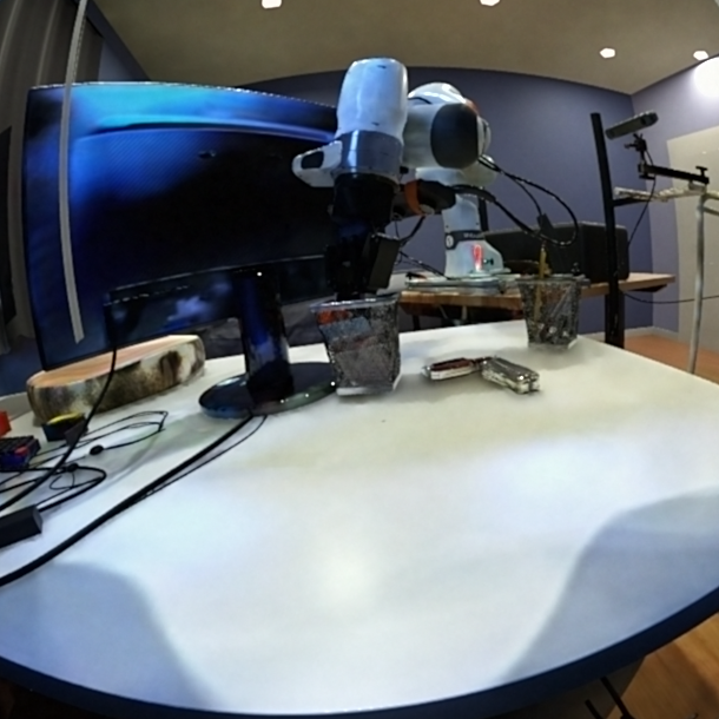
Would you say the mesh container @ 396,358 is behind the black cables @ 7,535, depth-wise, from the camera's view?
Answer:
Yes
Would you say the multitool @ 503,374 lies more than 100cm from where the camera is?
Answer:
No
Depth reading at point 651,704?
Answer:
Roughly 41.0cm
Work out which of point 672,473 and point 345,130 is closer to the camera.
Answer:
Point 672,473
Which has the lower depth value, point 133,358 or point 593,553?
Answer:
Point 593,553
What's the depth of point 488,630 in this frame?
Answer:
Roughly 12.5cm
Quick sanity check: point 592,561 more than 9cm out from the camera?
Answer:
Yes
